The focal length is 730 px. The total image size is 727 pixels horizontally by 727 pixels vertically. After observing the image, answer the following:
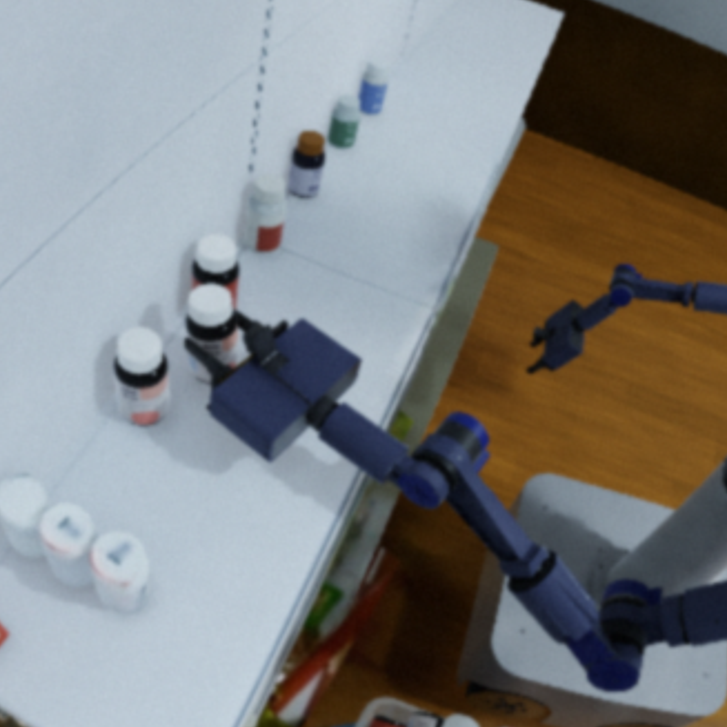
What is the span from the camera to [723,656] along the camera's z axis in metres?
1.482

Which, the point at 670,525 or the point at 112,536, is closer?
the point at 112,536

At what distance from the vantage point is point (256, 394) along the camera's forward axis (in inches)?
28.79

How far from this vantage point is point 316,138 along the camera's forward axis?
1039mm

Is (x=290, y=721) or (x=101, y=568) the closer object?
(x=101, y=568)

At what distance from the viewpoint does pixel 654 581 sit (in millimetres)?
1388

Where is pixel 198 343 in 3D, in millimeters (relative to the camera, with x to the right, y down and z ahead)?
(-178, -20, 778)

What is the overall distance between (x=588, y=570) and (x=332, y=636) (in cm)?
59.7

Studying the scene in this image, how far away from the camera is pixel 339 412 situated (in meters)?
0.736

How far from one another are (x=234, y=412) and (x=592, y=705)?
118.6 cm

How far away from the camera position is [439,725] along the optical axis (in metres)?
1.070

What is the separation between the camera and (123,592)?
60.7cm

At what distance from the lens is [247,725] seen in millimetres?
882

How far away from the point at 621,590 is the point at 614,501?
36.50 inches

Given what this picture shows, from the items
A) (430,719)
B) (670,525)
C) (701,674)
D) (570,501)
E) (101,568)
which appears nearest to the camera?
(101,568)

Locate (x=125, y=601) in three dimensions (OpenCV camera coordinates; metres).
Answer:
(-0.216, 0.221, 0.623)

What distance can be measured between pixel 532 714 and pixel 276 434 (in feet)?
4.107
